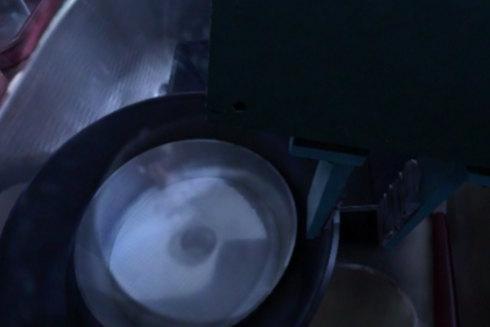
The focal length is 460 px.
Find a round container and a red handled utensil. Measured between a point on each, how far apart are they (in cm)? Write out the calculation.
Round container: at (181, 209), depth ≈ 32.6 cm
Red handled utensil: at (448, 322), depth ≈ 31.2 cm
Gap in the image plane ≈ 19.9 cm
Depth gap = 32.6 - 31.2 = 1.4 cm
Distance = sqrt(gap in the image plane^2 + depth gap^2) = sqrt(19.9^2 + 1.4^2) = 19.9 cm
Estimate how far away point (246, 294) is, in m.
0.286
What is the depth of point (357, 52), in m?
0.117
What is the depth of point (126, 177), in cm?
31.7
